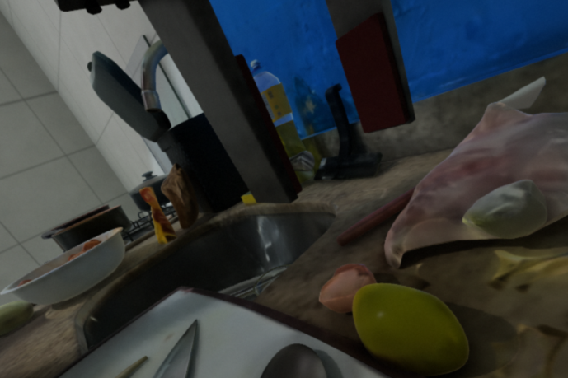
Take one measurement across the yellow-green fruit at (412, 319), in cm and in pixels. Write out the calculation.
True size: about 3.7 cm
Opposite edges: (400, 369), (420, 290)
Size in pixels = sqrt((420 - 400)^2 + (369 - 290)^2) = 81 px
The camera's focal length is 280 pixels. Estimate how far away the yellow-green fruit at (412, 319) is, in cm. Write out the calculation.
Distance = focal length * true size / size in pixels = 280 * 3.7 / 81 = 12.8 cm
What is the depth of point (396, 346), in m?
0.126
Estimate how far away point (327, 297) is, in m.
0.181
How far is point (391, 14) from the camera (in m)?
0.105
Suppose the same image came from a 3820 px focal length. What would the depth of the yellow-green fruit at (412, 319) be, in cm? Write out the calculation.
Distance = focal length * true size / size in pixels = 3820 * 3.7 / 81 = 174.5 cm
